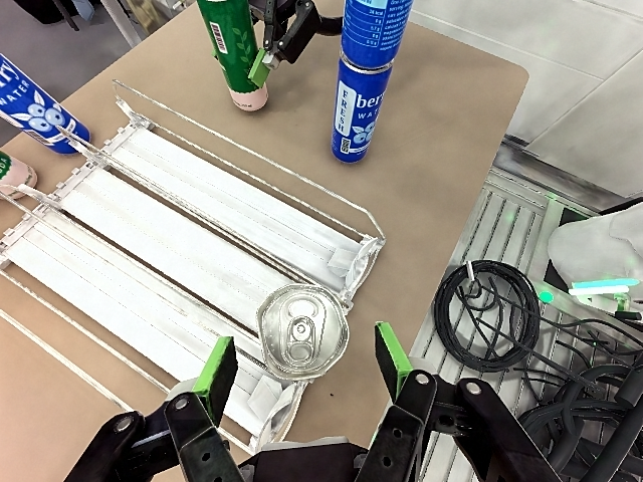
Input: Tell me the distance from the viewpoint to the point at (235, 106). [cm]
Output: Roughly 36.5 cm
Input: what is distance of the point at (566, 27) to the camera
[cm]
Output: Roughly 100.4 cm
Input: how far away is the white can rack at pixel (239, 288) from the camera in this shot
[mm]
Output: Roughly 266 mm
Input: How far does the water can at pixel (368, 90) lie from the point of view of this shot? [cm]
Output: Roughly 22.9 cm
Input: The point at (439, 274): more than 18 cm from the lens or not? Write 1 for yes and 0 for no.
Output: 1
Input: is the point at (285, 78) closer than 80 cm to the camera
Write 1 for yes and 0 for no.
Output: 1
